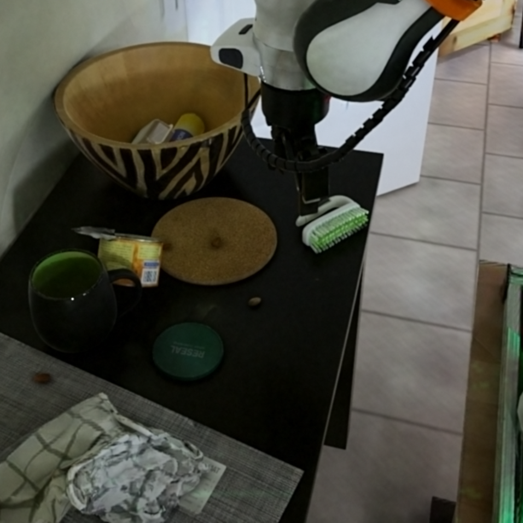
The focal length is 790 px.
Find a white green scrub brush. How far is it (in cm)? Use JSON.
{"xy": [345, 222], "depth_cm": 115.1}
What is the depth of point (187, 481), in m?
0.828
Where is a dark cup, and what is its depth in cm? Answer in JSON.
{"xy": [56, 303], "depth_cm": 91.9}
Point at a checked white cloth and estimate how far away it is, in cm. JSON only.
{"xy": [93, 480], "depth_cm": 74.5}
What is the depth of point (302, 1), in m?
0.727
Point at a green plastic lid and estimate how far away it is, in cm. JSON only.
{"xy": [178, 361], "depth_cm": 96.4}
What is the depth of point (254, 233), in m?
1.145
